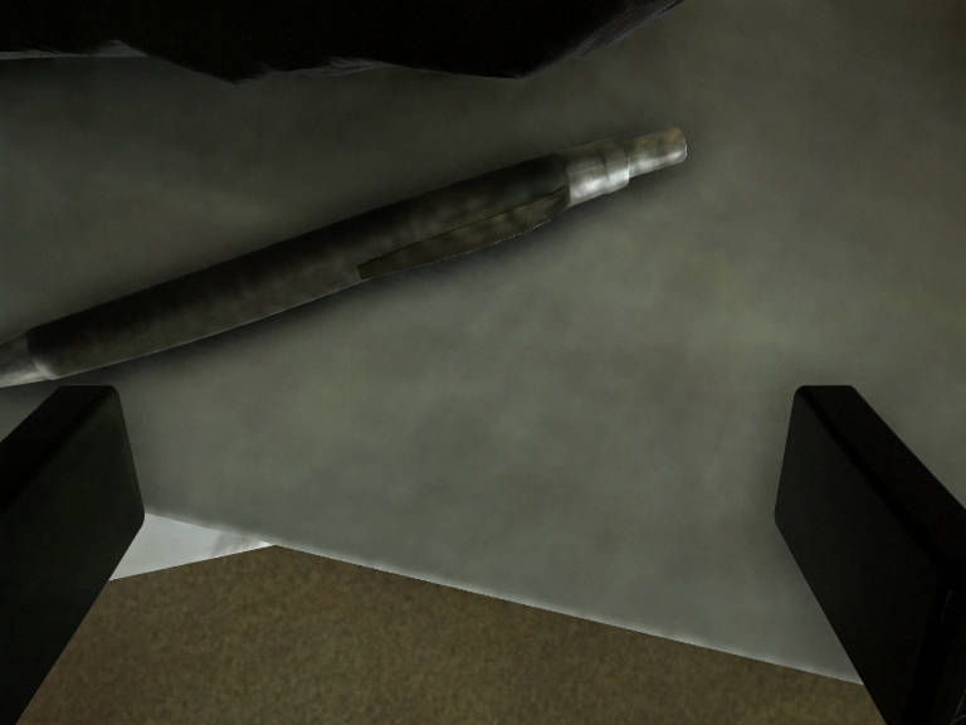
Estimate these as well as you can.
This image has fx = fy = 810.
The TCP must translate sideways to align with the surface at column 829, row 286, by 0.07 m right.
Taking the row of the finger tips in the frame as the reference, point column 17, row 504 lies below it.
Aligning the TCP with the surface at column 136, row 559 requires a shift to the left.
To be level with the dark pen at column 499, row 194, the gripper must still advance 0.03 m.
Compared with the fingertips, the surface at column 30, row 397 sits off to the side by 0.07 m left.
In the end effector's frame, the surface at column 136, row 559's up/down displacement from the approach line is 0.09 m down.
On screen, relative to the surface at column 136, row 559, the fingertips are higher.
